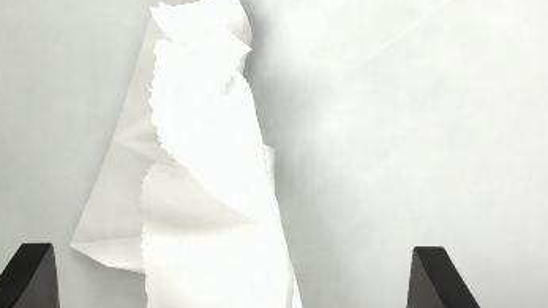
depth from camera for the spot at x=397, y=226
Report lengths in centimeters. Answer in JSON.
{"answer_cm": 23}
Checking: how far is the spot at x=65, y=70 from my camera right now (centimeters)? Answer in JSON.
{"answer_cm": 30}
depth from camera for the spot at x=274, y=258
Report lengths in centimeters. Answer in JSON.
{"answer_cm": 18}
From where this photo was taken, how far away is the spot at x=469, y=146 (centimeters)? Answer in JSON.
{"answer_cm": 21}
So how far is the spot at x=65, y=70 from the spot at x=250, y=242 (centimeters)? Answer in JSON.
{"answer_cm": 16}
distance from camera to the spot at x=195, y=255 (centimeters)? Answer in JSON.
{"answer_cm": 19}
